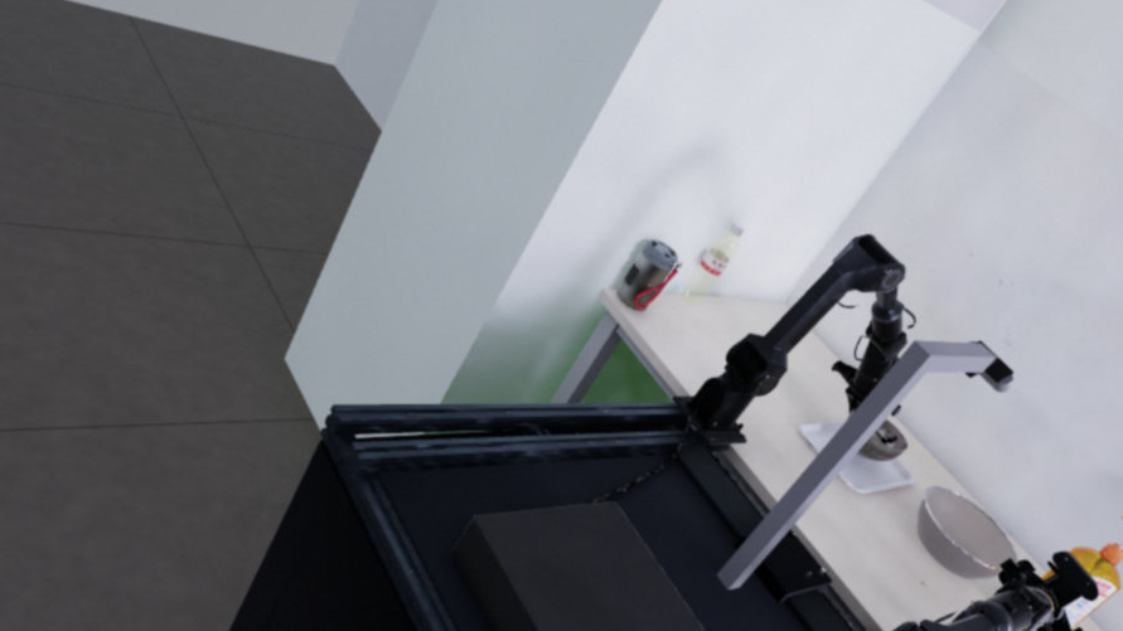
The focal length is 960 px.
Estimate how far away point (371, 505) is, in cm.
124.9
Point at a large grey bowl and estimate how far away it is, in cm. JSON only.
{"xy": [974, 544], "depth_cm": 196.6}
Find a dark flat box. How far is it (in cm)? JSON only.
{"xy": [533, 578], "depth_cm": 118.2}
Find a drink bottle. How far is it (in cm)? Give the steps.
Location: (710, 268)
Opposite edges: (686, 304), (740, 224)
Apparent size = sqrt((740 - 686)**2 + (304 - 224)**2) = 97 px
Physical size ~ 22.6 cm
Depth = focal length * physical size / apparent size = 960 * 22.6 / 97 = 223.7 cm
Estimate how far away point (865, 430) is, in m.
1.316
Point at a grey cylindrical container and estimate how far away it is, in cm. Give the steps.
Location: (653, 273)
Opposite edges: (627, 305), (669, 246)
Apparent size = sqrt((669 - 627)**2 + (305 - 246)**2) = 72 px
Physical size ~ 15.7 cm
Depth = focal length * physical size / apparent size = 960 * 15.7 / 72 = 209.3 cm
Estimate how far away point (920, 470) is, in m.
2.174
